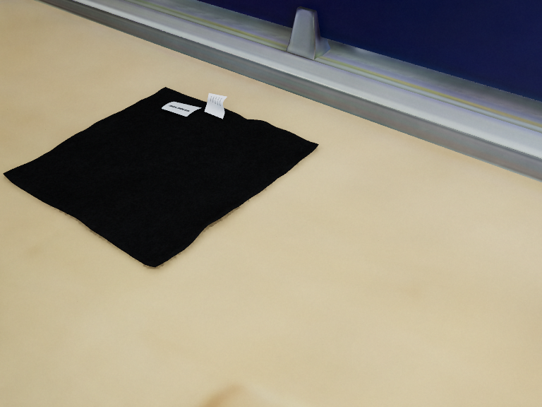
Length of the straight line joining pixel (71, 20) and the black towel at pixel (172, 178)? Tell me briefly.

roughly 63.1cm

Length of the straight line joining pixel (39, 92) and pixel (445, 104)? Tell me briefly.

roughly 64.5cm

Length of the straight line joining pixel (59, 376) and pixel (128, 368)? Tell me briefly.

roughly 6.5cm

